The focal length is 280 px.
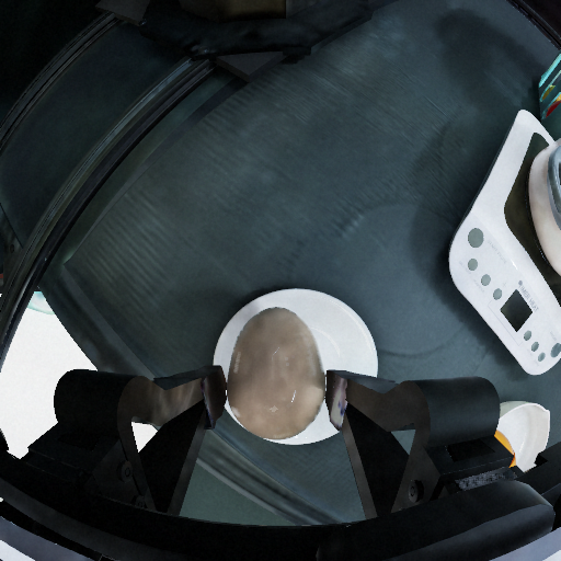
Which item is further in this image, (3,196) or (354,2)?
(3,196)

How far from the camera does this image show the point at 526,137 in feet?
0.465

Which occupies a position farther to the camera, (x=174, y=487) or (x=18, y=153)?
(x=18, y=153)

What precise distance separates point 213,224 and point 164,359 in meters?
0.095

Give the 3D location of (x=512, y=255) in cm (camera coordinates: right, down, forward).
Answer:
(15.0, -1.6, 13.9)

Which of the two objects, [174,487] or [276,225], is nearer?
[174,487]

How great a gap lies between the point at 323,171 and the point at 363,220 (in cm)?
4.1

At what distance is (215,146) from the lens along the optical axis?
17.5 centimetres

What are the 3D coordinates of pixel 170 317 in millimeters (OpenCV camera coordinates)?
(-71, 24, 172)

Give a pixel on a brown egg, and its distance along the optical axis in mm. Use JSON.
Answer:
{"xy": [268, 368], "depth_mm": 102}

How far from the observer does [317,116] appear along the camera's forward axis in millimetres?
176

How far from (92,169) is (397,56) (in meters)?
0.263

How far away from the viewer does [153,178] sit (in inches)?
6.88

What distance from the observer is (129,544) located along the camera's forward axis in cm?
2.4

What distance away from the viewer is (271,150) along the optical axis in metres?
0.175

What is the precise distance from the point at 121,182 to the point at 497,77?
1.228 ft

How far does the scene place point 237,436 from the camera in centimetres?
17.0

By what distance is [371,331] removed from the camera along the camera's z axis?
17.2 cm
